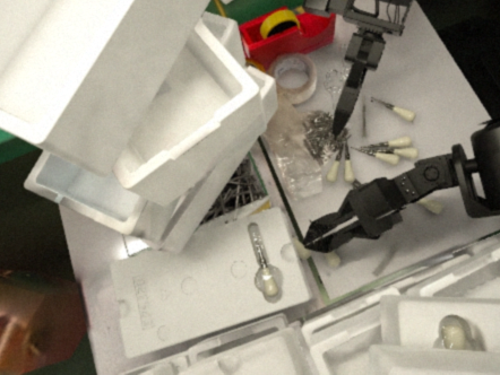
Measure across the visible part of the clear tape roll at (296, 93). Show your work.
Real size ≈ 11.1 cm
Edge pixels: (283, 54), (306, 99)
Size in pixels = √((306 − 283)² + (99 − 54)²) = 51 px
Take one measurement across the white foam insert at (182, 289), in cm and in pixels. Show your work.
Real size ≈ 33.2 cm
Edge pixels: (119, 311), (297, 252)
Size in pixels = √((297 − 119)² + (311 − 252)²) = 188 px
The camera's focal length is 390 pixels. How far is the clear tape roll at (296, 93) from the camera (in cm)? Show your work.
Distance from the camera = focal length × real size / size in pixels = 390 × 11.1 / 51 = 84.9 cm
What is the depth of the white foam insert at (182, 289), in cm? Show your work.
Distance from the camera = focal length × real size / size in pixels = 390 × 33.2 / 188 = 68.9 cm
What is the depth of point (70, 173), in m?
0.57
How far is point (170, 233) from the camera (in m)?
0.58
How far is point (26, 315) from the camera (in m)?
1.14
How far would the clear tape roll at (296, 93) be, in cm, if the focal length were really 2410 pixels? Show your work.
Distance from the camera = focal length × real size / size in pixels = 2410 × 11.1 / 51 = 524.5 cm
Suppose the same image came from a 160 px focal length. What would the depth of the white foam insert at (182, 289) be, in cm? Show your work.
Distance from the camera = focal length × real size / size in pixels = 160 × 33.2 / 188 = 28.3 cm
